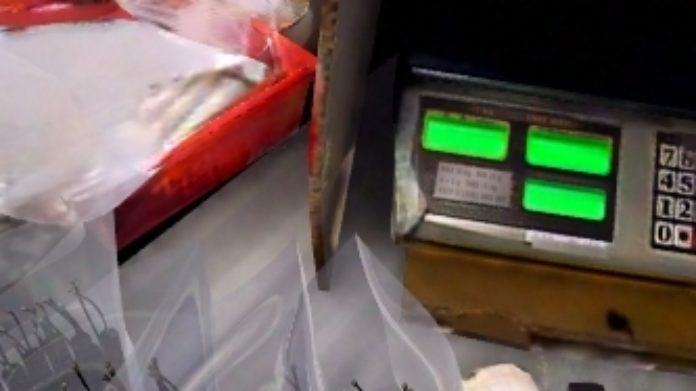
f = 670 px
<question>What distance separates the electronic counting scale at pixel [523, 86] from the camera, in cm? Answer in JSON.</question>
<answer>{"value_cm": 51.2}</answer>
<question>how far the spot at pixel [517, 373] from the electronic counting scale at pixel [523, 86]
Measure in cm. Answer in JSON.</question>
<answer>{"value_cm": 21.3}</answer>
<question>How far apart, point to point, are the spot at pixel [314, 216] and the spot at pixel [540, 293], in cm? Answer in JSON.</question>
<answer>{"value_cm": 18.8}</answer>
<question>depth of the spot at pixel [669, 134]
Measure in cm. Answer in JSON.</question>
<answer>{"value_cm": 51.6}</answer>
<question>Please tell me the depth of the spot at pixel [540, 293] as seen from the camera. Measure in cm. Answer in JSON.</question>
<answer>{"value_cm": 50.3}</answer>
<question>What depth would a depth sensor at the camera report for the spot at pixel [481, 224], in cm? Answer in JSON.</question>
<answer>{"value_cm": 50.1}</answer>
